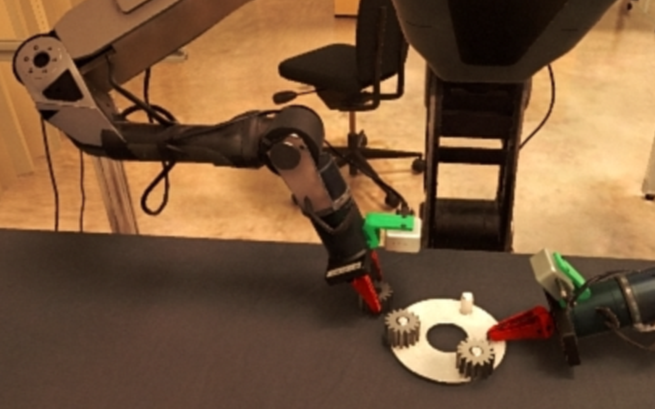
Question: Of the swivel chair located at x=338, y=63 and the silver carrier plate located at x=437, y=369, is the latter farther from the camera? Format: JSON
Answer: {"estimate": false}

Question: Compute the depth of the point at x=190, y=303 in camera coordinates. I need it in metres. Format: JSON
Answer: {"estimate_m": 0.787}

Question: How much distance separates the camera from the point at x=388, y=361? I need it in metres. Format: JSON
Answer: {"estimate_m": 0.681}

